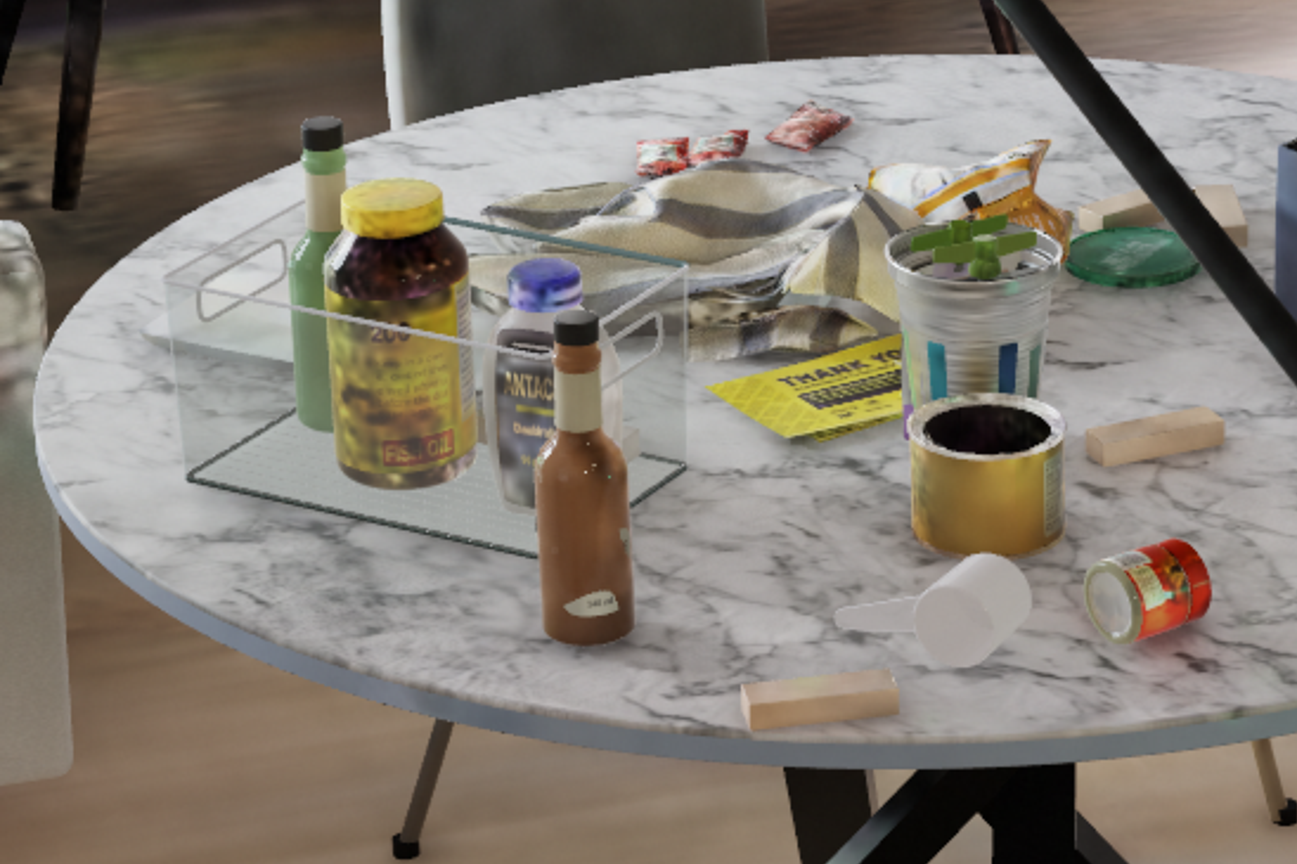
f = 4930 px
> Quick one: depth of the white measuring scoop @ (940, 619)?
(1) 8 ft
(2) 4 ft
1
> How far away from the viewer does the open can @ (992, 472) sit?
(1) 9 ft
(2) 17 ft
1
